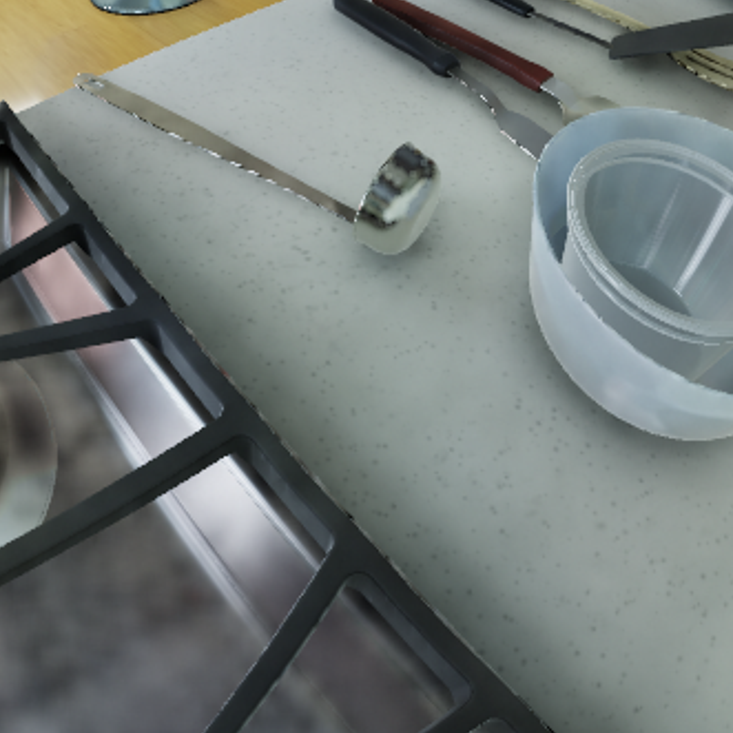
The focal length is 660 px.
Prompt: How far off is the metal ladle at column 401, row 211 from whoever took this picture? [cm]
Response: 30.3

Prompt: Next, the distance between the point at column 304, row 14 and the metal ladle at column 401, row 211. [cm]
Response: 27.7

Prompt: Which sits closer to the camera, the point at column 649, row 3 or the point at column 630, row 545, in this frame?
Response: point at column 630, row 545

Prompt: Compare the depth of the point at column 304, row 14 and the point at column 49, row 346; which is closer to the camera?
Response: point at column 49, row 346

Prompt: Is the gap between the camera and the point at column 184, row 683 smaller than 30 cm? Yes or no?
Response: Yes.

Prompt: For this image, determine the depth of the point at column 131, row 238. [cm]
Response: 33.3

Prompt: From the point at column 184, row 683, how far is the point at column 649, row 3? [cm]
Response: 65.0

Prompt: What depth would a depth sensor at the camera report for the point at column 164, row 308? [cm]
Response: 25.5

